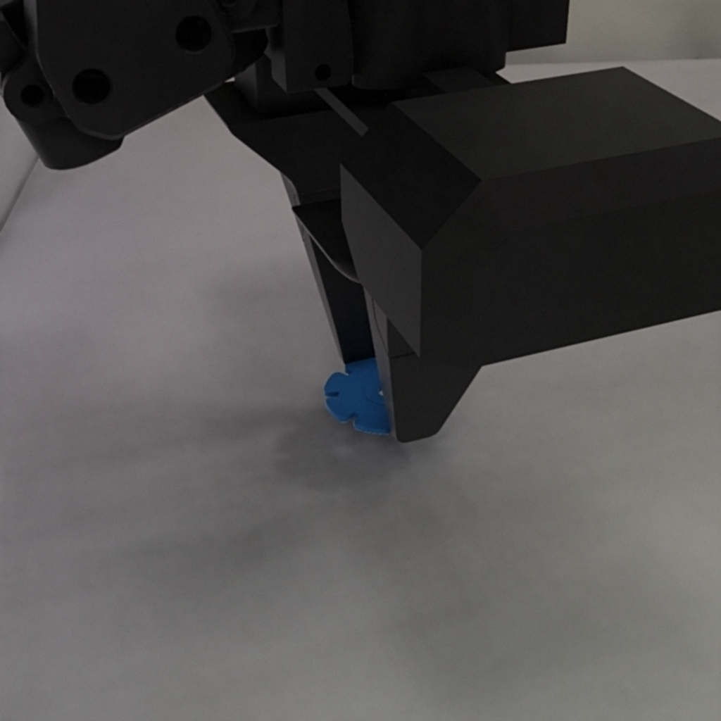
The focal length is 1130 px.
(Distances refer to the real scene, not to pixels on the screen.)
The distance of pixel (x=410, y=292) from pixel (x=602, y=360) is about 170 millimetres.
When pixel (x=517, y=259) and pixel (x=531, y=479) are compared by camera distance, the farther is pixel (x=531, y=479).
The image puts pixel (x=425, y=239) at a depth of 160 millimetres.
